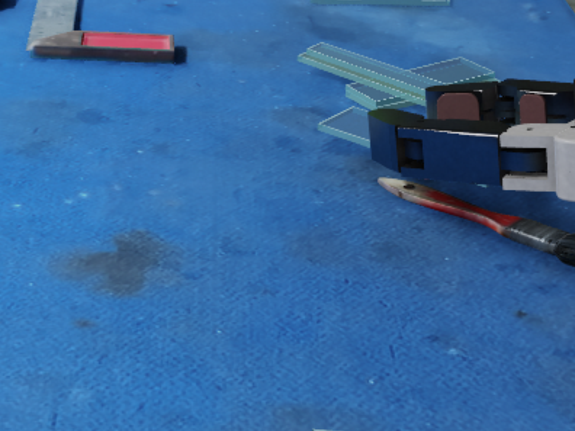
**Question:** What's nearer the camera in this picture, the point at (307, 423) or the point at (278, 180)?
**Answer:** Going with the point at (307, 423).

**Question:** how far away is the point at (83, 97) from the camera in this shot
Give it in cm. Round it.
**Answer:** 114 centimetres, roughly.

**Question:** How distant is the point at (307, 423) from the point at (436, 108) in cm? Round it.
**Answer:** I'd say 35 centimetres.

